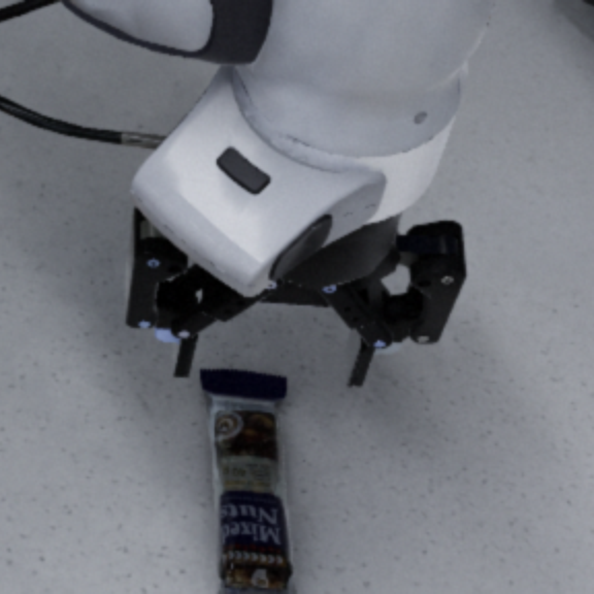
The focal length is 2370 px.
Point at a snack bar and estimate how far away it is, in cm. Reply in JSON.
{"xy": [256, 516], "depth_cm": 114.1}
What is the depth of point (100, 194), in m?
1.333
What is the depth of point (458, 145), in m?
1.412
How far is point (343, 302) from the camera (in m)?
1.006
